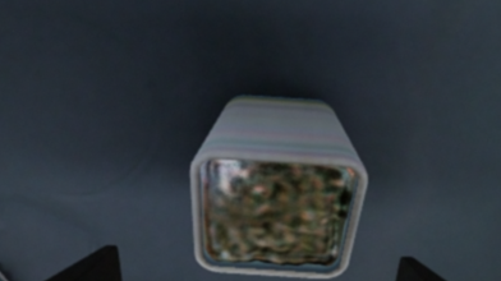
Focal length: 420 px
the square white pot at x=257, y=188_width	49 mm
